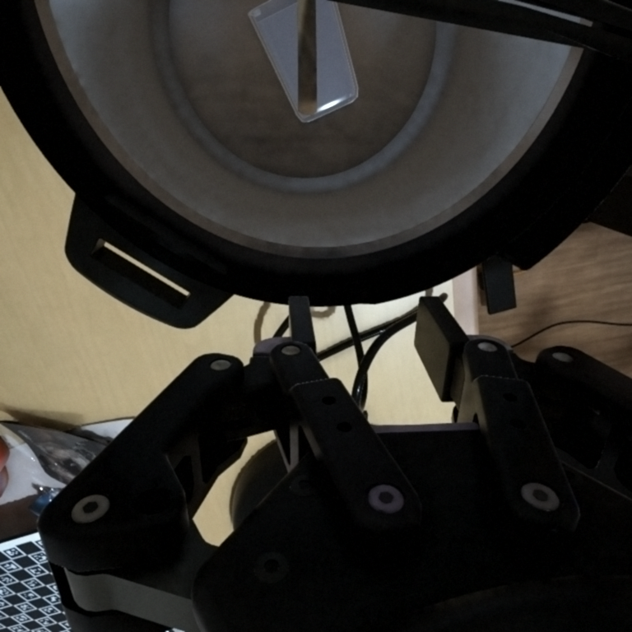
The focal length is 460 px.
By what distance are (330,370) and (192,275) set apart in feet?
1.016

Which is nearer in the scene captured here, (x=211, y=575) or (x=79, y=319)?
(x=211, y=575)

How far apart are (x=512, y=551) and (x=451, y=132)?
0.262m

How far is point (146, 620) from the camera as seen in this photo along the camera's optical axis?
8.1 centimetres

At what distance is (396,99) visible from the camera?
0.335 meters

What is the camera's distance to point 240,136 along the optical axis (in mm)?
339

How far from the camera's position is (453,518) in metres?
0.078

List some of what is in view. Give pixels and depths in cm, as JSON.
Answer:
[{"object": "black power cord", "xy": [394, 327], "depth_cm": 35.8}]

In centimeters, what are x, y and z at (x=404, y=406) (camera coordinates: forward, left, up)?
(53.1, -10.2, -10.4)

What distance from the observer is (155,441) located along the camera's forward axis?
0.090 metres

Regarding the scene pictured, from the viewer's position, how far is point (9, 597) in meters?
0.556

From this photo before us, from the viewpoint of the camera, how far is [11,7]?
0.185m

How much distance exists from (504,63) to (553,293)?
1203 mm

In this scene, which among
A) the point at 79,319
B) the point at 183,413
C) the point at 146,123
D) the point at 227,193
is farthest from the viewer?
the point at 79,319

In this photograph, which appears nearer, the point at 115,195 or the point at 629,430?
the point at 629,430

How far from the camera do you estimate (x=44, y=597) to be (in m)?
0.562

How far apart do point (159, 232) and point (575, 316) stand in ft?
4.566

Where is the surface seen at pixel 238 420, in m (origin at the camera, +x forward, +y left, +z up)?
(0.123, 0.021, -0.028)
